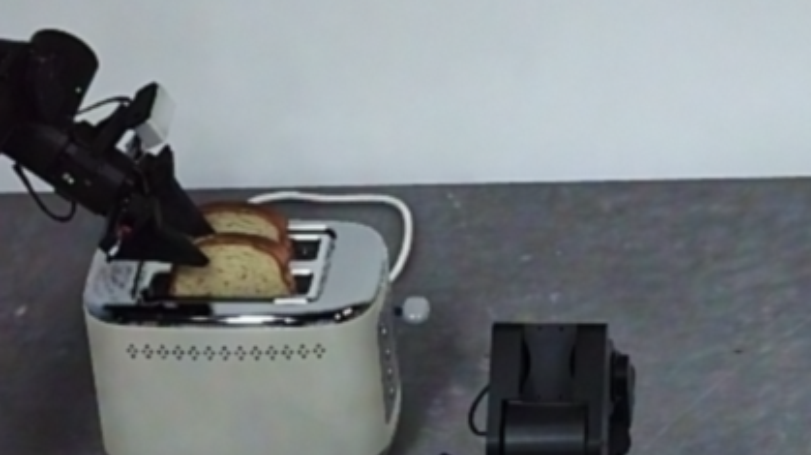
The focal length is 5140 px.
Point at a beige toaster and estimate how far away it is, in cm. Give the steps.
Location: (221, 399)
Edges: (93, 370), (396, 342)
Apparent size = sqrt((396 - 93)^2 + (370 - 342)^2) = 304 px
True size ≈ 25.7 cm
Distance = focal length * true size / apparent size = 5140 * 25.7 / 304 = 434.5 cm
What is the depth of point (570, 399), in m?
3.781
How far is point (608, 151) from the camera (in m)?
4.722
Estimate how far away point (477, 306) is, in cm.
457.7
